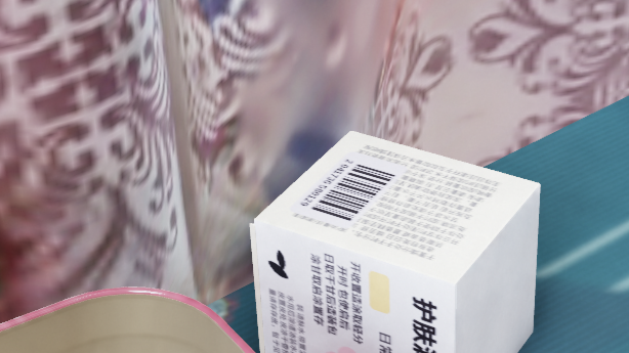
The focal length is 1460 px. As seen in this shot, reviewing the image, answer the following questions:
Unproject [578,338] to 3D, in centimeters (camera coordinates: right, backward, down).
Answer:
(6.5, -35.8, 4.0)

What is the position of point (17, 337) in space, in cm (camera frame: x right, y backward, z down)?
(-5.6, -27.9, 3.1)

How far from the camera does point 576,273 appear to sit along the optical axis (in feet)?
1.243

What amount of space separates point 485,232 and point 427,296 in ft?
0.068

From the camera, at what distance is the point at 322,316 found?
33.4cm

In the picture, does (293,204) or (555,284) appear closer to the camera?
(293,204)

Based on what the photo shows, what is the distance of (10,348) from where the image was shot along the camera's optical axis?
0.279 metres

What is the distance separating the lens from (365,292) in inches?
12.68

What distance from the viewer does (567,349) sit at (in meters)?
0.355

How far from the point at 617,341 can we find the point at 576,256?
35 millimetres

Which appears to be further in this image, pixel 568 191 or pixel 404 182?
pixel 568 191

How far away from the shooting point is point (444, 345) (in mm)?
317

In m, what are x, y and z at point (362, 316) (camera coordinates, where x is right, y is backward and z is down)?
(0.011, -0.327, 0.031)

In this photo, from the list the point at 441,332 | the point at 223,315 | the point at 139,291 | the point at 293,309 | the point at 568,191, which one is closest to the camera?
the point at 139,291

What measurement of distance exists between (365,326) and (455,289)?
0.095 feet

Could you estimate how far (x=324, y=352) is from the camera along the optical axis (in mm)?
339

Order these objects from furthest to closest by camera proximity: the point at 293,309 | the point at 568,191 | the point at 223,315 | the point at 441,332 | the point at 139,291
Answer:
the point at 568,191 > the point at 223,315 > the point at 293,309 > the point at 441,332 > the point at 139,291

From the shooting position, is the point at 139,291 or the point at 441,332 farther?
the point at 441,332

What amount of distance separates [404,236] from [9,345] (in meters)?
0.091

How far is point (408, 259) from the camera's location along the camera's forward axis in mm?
315

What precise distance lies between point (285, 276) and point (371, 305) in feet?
0.074

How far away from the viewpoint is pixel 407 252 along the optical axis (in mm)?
317

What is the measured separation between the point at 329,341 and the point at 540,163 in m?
0.113
